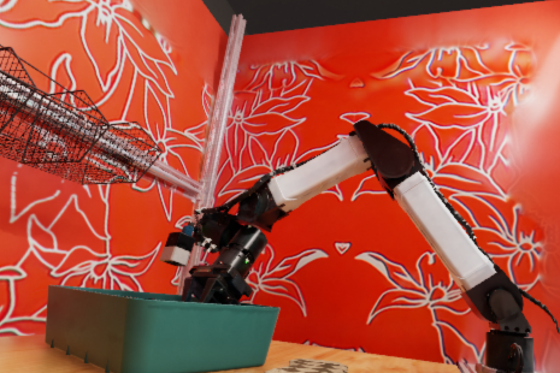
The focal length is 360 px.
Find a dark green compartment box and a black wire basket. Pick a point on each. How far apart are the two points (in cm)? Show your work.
Dark green compartment box: at (225, 343), depth ≈ 47.0 cm
Black wire basket: at (37, 161), depth ≈ 57.1 cm
Gap in the image plane ≈ 41.6 cm
Depth gap = 57.1 - 47.0 = 10.1 cm
Distance = √(gap in the image plane² + depth gap²) = √(41.6² + 10.1²) = 42.8 cm
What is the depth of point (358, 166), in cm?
62.6
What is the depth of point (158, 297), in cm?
69.9
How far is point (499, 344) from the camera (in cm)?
50.7
